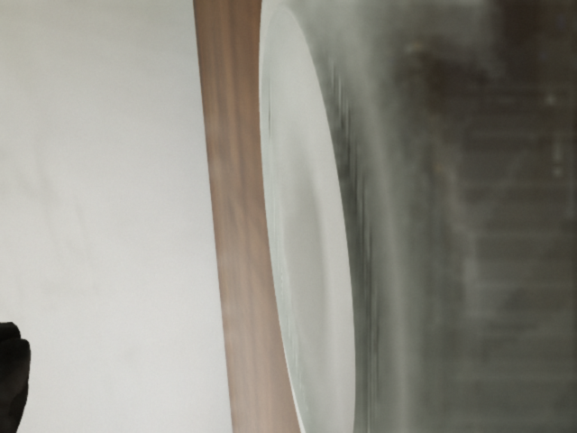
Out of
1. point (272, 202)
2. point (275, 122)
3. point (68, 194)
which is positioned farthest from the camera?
point (68, 194)

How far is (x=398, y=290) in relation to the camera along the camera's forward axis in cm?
6.2

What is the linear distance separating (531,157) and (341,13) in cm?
3.7

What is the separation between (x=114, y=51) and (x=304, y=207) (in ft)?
0.985

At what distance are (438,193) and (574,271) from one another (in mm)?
16

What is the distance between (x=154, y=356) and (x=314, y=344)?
0.426 metres

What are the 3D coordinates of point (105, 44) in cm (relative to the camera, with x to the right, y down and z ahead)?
(-13.4, -12.5, 35.9)

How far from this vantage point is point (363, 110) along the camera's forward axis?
2.68 inches

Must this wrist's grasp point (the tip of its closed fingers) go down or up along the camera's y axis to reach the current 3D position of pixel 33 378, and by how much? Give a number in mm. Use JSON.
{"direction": "down", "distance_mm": 129}

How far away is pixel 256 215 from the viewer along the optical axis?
1.060ft

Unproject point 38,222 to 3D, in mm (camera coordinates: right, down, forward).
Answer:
(-203, 5, 400)

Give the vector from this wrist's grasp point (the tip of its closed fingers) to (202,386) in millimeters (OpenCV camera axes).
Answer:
(-96, 169, 478)

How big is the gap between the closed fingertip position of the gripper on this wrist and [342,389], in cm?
2.6

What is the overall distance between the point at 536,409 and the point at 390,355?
0.063 ft

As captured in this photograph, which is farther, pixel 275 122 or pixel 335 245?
pixel 275 122

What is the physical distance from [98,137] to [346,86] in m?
0.353

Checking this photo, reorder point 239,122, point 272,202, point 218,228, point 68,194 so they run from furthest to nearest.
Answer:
point 218,228
point 68,194
point 239,122
point 272,202

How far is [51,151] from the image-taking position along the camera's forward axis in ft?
1.244

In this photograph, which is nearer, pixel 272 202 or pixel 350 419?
pixel 350 419

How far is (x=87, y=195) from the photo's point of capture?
40.6 centimetres

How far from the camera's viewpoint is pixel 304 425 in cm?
15.2

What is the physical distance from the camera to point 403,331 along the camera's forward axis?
0.062m

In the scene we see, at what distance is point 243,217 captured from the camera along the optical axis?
35.5cm

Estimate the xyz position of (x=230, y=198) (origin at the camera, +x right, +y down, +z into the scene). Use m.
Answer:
(-0.045, -0.014, 0.381)

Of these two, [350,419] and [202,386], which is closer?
[350,419]

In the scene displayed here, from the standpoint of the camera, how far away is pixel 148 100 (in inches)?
15.35

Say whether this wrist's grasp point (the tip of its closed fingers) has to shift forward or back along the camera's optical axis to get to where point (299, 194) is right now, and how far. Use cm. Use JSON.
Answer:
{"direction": "forward", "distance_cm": 4.5}
